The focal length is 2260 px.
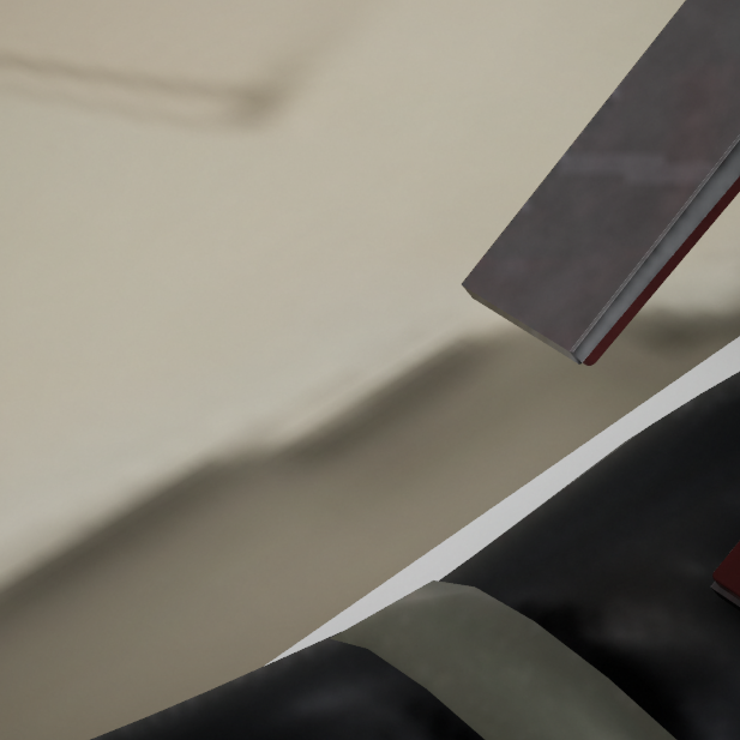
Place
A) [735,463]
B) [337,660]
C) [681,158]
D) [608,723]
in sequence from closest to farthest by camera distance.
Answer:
[681,158] → [608,723] → [337,660] → [735,463]

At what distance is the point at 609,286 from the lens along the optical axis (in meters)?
0.315

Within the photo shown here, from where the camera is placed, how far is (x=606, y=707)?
386 millimetres

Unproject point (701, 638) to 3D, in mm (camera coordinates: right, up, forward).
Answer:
(59, -47, 398)

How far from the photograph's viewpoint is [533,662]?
1.303ft

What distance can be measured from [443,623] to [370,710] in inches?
1.05

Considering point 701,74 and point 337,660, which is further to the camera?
point 337,660

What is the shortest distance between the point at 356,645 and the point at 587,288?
0.122 m

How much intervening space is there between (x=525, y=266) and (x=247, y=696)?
12.0cm

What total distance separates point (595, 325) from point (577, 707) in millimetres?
98

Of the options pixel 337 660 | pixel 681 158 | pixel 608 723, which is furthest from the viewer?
pixel 337 660

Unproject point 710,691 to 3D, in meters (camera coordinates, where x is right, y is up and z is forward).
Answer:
(0.059, -0.056, 0.388)

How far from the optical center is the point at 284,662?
16.55 inches

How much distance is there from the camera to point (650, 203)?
1.043 ft

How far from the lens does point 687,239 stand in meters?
0.319

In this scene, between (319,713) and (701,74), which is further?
(319,713)

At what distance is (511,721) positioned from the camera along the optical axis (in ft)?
1.266

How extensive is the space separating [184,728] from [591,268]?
13.1 centimetres

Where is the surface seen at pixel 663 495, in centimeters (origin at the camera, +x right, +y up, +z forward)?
(5.7, -2.4, 43.5)

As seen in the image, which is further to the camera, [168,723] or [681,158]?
[168,723]

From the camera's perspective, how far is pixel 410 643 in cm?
40.9

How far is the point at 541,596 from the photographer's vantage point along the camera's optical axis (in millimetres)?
415

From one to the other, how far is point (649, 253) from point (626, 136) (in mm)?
22
